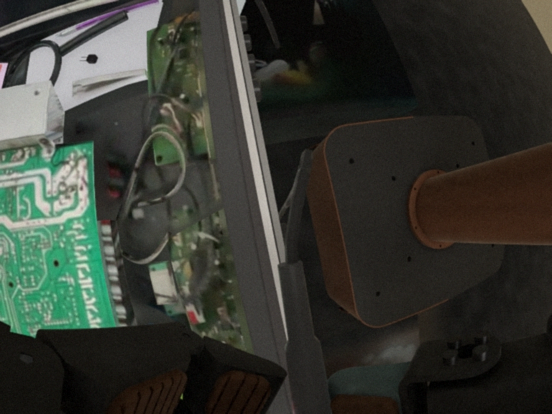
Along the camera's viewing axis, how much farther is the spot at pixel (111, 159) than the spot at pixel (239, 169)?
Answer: about 6.7 centimetres
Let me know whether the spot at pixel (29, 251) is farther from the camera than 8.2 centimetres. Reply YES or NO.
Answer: YES
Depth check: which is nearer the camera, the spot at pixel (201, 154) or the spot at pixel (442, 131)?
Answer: the spot at pixel (201, 154)
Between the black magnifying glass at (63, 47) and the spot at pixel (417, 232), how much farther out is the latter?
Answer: about 38.3 centimetres
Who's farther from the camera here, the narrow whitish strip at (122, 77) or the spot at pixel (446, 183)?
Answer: the spot at pixel (446, 183)
